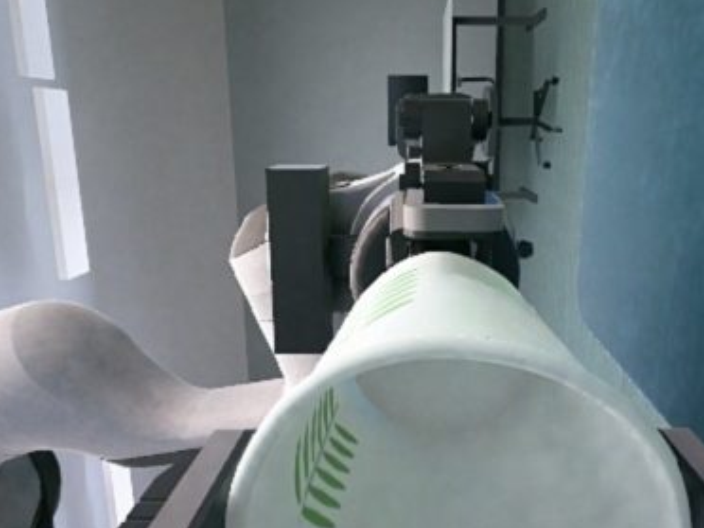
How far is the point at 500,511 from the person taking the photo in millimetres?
128

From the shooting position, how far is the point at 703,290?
0.431 meters

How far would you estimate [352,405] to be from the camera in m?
0.154

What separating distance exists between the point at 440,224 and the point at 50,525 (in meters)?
0.576

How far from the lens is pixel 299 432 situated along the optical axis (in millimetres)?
112

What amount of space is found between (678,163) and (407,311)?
48.0 centimetres

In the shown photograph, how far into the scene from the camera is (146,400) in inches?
17.04

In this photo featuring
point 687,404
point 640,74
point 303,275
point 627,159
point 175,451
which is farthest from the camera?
point 627,159

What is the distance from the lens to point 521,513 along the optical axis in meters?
0.124

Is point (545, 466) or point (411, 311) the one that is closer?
point (411, 311)

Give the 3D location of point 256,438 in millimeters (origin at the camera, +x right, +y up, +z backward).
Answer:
(-13, -24, -81)

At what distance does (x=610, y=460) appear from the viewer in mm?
101

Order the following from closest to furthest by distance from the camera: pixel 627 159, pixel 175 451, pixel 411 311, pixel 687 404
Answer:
1. pixel 411 311
2. pixel 175 451
3. pixel 687 404
4. pixel 627 159

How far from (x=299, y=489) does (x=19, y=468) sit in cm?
52.5

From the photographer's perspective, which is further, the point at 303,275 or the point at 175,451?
the point at 175,451

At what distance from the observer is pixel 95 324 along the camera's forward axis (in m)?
0.452

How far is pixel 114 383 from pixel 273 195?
9.51 inches

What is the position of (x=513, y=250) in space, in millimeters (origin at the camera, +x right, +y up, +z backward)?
(70, 6, -234)

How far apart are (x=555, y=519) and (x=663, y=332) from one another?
467mm

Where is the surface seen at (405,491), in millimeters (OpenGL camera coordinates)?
(14, -56, -140)

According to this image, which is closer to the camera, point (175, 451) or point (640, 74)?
point (175, 451)

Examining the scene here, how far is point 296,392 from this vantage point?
78 mm

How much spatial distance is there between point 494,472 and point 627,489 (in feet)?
0.167
